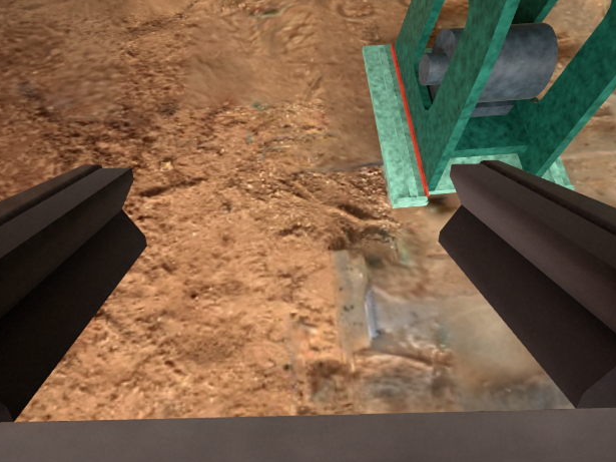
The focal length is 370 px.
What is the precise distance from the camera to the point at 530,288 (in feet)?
0.22

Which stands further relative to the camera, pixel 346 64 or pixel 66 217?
pixel 346 64

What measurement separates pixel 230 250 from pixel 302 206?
0.24 m

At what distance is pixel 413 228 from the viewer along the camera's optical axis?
1.06 m

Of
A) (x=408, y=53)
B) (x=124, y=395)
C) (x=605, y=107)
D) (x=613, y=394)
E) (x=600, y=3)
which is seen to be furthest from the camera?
(x=600, y=3)

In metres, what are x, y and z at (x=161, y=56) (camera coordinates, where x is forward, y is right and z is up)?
(1.293, -0.517, 0.616)

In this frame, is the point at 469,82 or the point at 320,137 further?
the point at 320,137

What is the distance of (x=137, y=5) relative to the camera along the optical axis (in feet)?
4.55

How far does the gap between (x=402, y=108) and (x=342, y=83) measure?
224mm

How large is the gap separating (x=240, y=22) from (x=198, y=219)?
0.80 metres

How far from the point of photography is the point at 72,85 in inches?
48.81

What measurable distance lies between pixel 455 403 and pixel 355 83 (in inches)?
39.38

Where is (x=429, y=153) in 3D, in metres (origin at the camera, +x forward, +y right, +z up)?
(1.037, 0.337, 0.214)

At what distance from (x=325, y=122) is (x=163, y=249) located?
634mm

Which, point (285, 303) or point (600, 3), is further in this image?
point (600, 3)

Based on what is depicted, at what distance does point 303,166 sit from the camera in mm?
1136

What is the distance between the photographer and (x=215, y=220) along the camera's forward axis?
1071 mm

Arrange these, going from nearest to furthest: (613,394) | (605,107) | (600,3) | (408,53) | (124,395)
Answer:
(613,394) < (124,395) < (408,53) < (605,107) < (600,3)

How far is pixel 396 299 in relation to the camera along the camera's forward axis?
0.99 metres

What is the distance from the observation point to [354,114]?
1.21 metres

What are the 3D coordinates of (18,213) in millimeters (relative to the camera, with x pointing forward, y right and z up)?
(61, -49, 3)

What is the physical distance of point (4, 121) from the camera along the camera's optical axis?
118.3 centimetres

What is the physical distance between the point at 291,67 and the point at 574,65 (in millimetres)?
807
